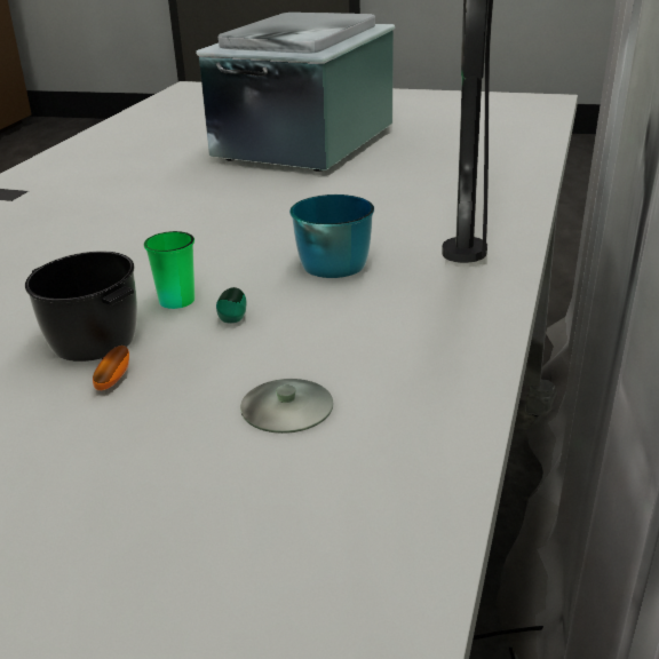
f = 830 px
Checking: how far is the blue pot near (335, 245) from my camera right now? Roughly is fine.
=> about 104 centimeters
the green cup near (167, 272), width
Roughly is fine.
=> about 5 centimeters
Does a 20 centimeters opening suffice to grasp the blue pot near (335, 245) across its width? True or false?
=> true
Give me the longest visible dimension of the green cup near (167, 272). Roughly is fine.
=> about 9 centimeters
